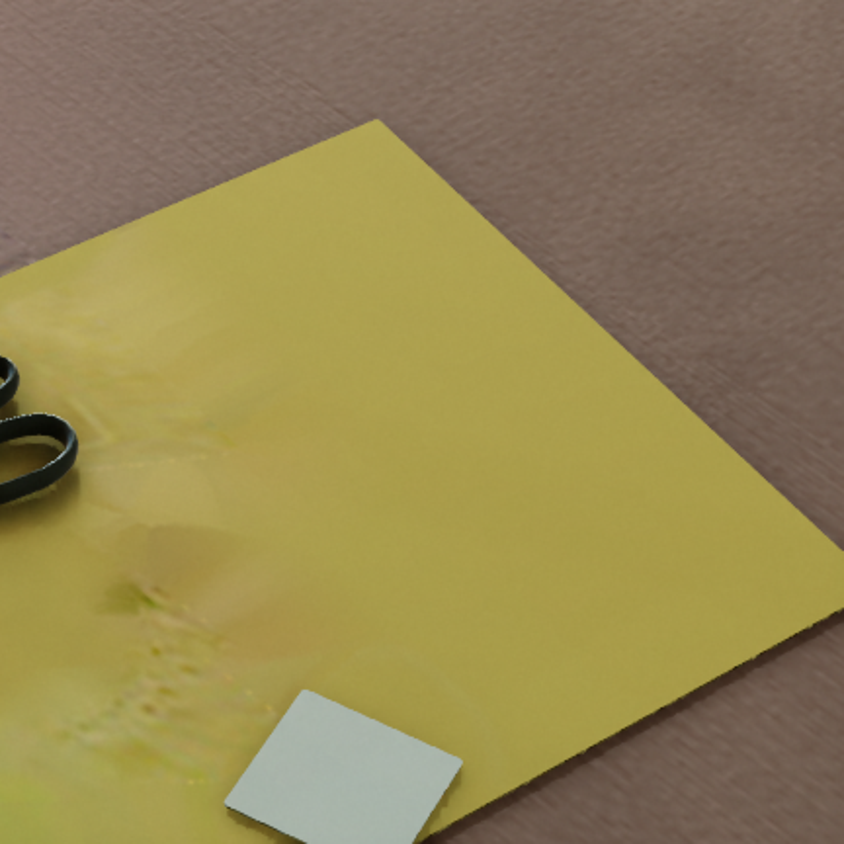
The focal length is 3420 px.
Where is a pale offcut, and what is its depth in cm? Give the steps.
Pixel: (303, 794)
Endpoints: (262, 746), (425, 821)
Size in the image = √((425 − 262)² + (821 − 746)²) = 179 px
Real size ≈ 6.0 cm
Distance = focal length × real size / size in the image = 3420 × 6.0 / 179 = 114.6 cm
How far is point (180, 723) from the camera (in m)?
1.15
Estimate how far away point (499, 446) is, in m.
1.25
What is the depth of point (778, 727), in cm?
116.6
